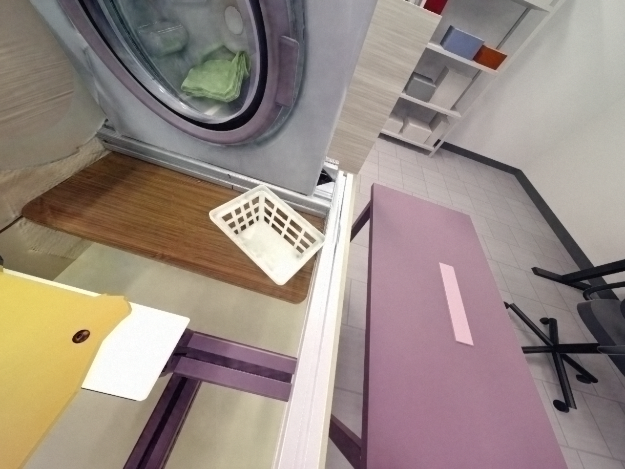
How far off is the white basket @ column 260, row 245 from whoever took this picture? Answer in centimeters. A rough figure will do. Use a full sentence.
The camera is separated from the white basket @ column 260, row 245 by 32 centimetres.
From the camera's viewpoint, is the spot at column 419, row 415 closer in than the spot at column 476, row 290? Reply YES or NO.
YES
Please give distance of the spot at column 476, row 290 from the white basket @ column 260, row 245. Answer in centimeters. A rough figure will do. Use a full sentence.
The segment joining the spot at column 476, row 290 and the white basket @ column 260, row 245 has a length of 64 centimetres.
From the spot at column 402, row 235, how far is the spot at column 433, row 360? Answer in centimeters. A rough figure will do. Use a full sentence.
The spot at column 402, row 235 and the spot at column 433, row 360 sit about 34 centimetres from each other.
